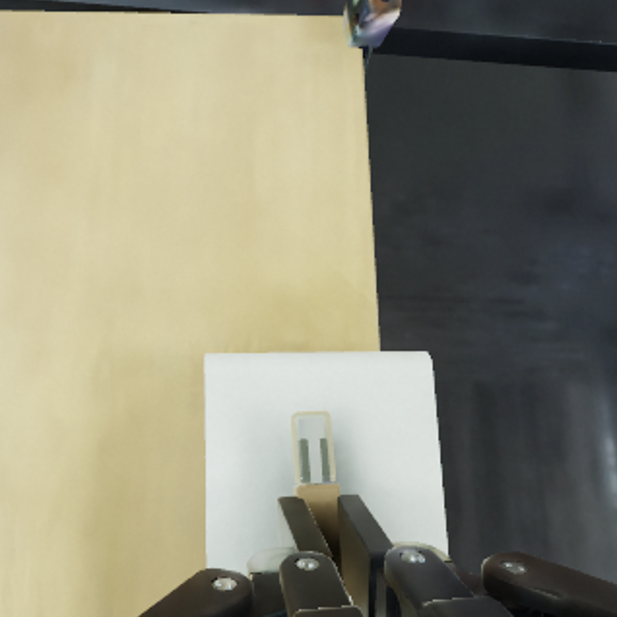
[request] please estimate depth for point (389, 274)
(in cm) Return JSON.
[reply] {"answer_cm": 110.9}
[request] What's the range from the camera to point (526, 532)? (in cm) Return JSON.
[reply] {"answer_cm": 100.6}
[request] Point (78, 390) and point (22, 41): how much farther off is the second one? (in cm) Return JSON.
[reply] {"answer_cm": 4.7}
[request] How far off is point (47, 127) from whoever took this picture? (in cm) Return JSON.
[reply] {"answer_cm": 26.5}
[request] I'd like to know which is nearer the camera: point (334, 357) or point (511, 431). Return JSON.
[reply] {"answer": "point (334, 357)"}
